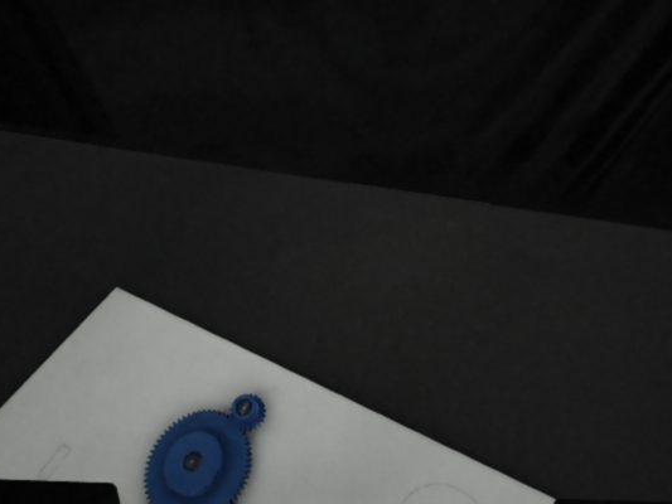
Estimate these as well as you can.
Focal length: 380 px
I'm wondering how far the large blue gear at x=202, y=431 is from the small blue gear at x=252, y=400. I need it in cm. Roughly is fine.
3 centimetres
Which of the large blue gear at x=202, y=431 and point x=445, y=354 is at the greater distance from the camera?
Point x=445, y=354
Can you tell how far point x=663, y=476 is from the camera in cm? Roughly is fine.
24 centimetres
